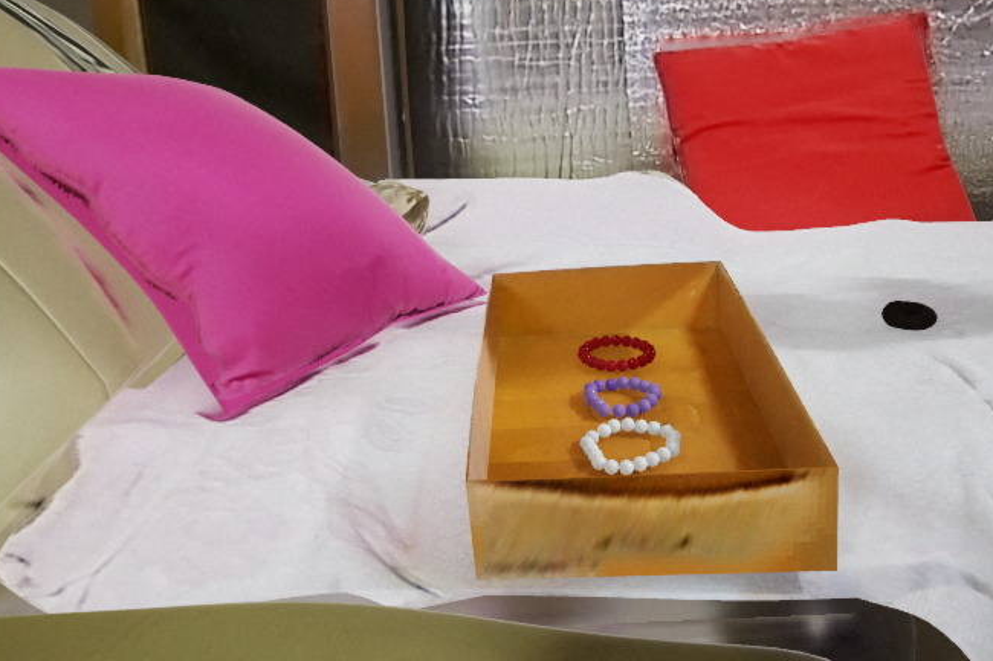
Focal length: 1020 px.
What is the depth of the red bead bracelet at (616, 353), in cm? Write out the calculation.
True size ≈ 6.4 cm
Opposite edges: (577, 353), (655, 353)
Size in pixels = 655 - 577 = 78 px
Distance = focal length × true size / size in pixels = 1020 × 6.4 / 78 = 83.7 cm
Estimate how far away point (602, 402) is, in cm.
75.2
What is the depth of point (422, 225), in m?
1.214
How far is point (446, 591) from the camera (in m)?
0.566
